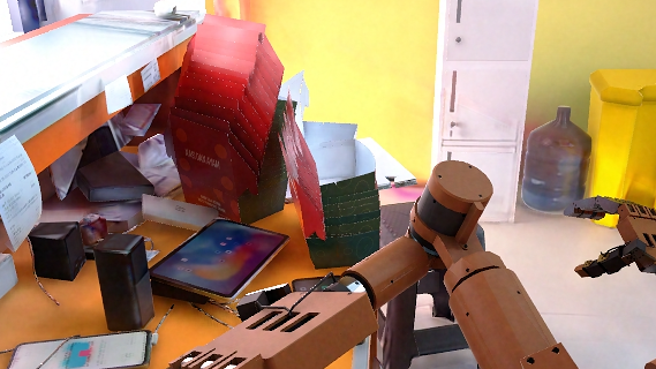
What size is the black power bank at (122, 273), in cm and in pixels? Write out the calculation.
Physical size ≈ 13.8 cm
Endpoints: (117, 233), (131, 330)
Apparent size = √((131 - 117)² + (330 - 233)²) = 98 px
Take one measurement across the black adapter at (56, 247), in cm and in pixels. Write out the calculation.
Physical size ≈ 9.5 cm
Endpoints: (52, 222), (63, 280)
Apparent size = √((63 - 52)² + (280 - 222)²) = 59 px
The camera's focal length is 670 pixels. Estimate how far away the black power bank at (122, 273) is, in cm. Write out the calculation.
Depth = focal length · physical size / apparent size = 670 · 13.8 / 98 = 94.3 cm
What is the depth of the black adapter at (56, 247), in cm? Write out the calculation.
Depth = focal length · physical size / apparent size = 670 · 9.5 / 59 = 107.9 cm
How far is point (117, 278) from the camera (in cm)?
90.1
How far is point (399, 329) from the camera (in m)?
2.00
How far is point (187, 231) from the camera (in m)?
1.22
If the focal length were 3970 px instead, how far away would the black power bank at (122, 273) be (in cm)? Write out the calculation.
Depth = focal length · physical size / apparent size = 3970 · 13.8 / 98 = 559.0 cm
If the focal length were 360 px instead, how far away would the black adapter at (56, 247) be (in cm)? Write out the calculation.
Depth = focal length · physical size / apparent size = 360 · 9.5 / 59 = 58.0 cm
